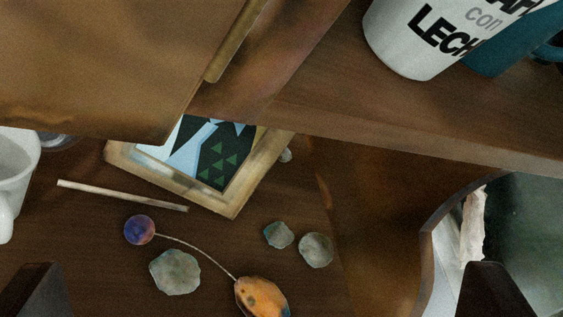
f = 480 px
closest to lens, the grey pebble at (274, 235) or pixel (155, 85):
pixel (155, 85)
pixel (76, 27) distance from viewpoint (cm):
13
line length the grey stone at (318, 246) to pixel (155, 85) (cm):
48
camera range to the pale stick at (139, 199) (cm):
54
